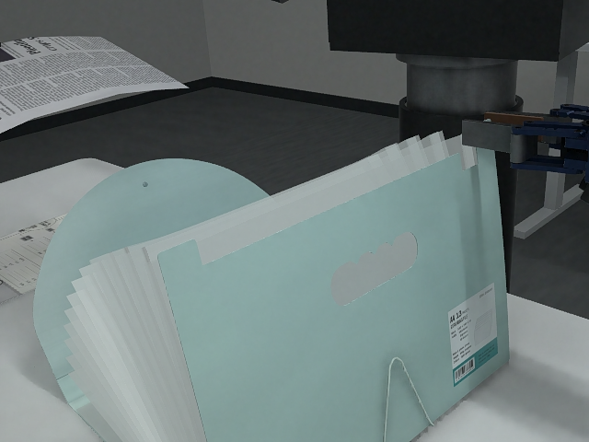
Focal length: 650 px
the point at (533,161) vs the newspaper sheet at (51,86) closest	The point at (533,161)
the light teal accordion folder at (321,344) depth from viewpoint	0.460m
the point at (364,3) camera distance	0.791m
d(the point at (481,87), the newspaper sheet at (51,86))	0.486m
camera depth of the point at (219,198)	0.787m
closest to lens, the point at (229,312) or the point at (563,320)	The point at (229,312)
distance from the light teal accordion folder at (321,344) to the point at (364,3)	0.488m
